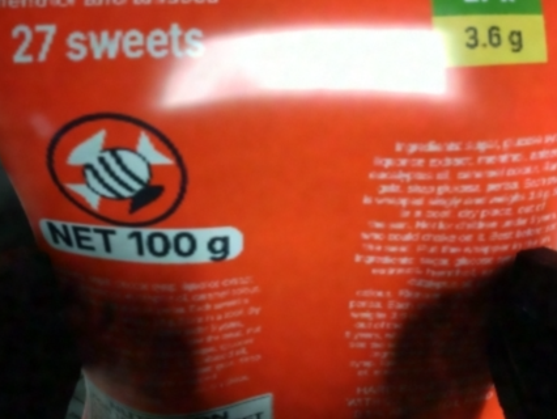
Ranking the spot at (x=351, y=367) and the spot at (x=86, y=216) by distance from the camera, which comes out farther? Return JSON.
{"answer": "spot at (x=351, y=367)"}
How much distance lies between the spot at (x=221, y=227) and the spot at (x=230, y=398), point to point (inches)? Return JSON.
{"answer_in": 1.4}
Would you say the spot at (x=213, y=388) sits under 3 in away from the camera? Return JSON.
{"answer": false}
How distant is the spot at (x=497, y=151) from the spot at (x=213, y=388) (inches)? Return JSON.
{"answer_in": 2.4}
